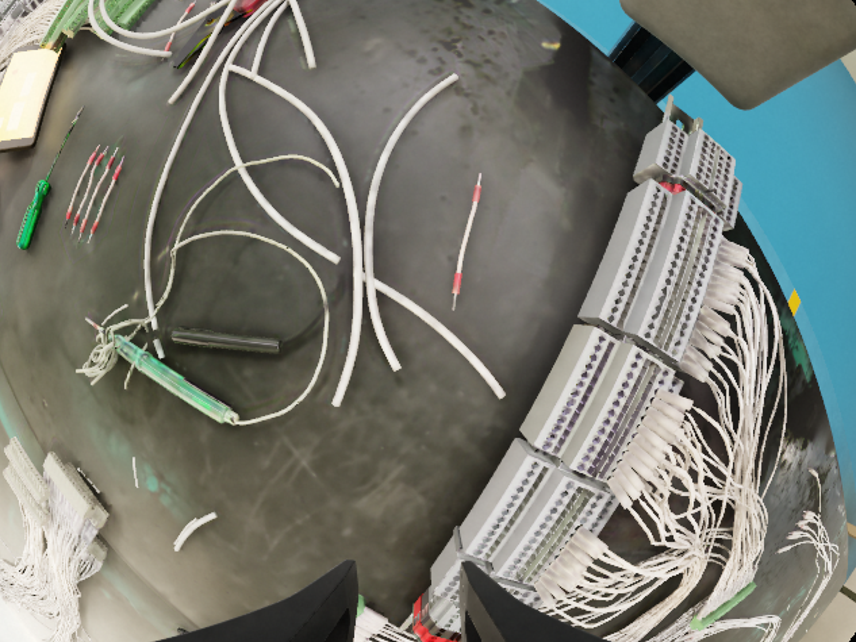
How much farther forward along the approach axis is the green cylinder @ (154, 368) than the fingertips? I need it in centimetres. Round it. Don't use digits.
Eleven centimetres.
The gripper needs to line up with the red handled wire stripper @ (249, 7); what side-to-side move does that take? I need it in centimetres. Round it. Don't use digits.
Left: thirteen centimetres.
The white harnesses @ (84, 538), left of the hand or right of it?
Left.
